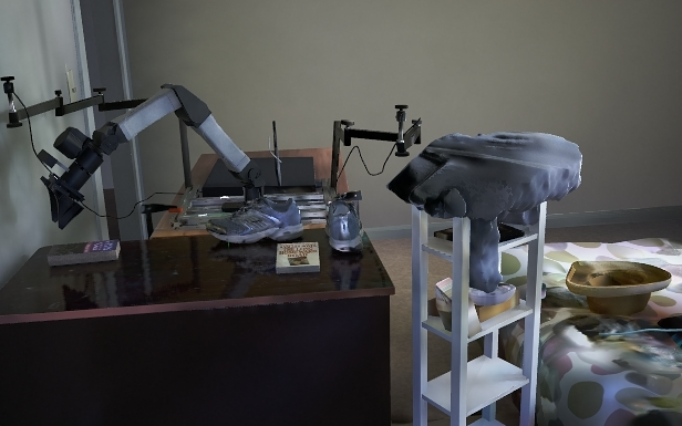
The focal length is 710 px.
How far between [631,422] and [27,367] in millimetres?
1446

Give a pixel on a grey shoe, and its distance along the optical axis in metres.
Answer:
(289, 219), 1.938 metres

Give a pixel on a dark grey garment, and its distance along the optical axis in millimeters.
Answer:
[525, 168], 1643 millimeters

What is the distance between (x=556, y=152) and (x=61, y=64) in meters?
1.716

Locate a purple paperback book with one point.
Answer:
(92, 248)

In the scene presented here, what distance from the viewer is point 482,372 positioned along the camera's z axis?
6.606 feet

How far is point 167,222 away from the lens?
2.194m

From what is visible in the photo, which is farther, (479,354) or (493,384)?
(479,354)

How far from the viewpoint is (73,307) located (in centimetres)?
154.9

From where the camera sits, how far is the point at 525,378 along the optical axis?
6.484 feet

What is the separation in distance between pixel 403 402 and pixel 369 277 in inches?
41.24

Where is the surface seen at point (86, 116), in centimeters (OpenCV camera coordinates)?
(-98.8, -37.5, 275.4)

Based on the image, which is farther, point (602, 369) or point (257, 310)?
point (602, 369)

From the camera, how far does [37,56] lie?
2.199m

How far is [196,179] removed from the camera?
2.704 meters

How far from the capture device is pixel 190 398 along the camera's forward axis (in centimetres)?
162.3

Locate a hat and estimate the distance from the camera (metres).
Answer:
[631,282], 2.366 metres

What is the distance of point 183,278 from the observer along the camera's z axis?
1697 millimetres

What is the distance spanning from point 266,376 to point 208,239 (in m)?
0.504

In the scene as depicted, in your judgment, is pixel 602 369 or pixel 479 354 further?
pixel 479 354

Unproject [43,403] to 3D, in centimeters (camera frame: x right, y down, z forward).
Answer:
(-66.4, 42.5, 158.3)
